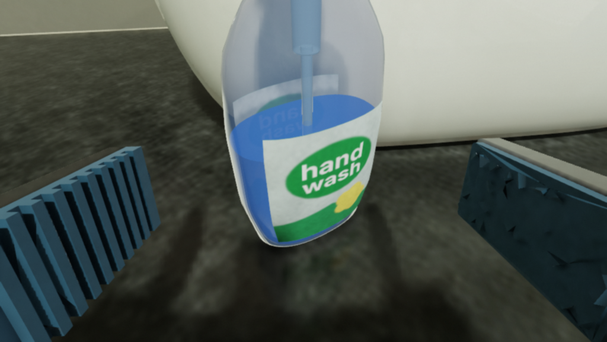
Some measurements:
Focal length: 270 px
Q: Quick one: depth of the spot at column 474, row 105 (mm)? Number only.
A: 155
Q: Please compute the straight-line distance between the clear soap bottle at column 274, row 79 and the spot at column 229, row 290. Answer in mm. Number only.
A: 97
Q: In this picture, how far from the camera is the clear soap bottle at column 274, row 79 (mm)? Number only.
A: 78
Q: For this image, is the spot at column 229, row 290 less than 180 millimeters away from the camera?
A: yes
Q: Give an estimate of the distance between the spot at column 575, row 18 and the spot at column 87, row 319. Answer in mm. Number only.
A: 252
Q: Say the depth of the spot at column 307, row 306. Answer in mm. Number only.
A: 119
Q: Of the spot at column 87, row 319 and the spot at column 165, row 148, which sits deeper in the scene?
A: spot at column 165, row 148
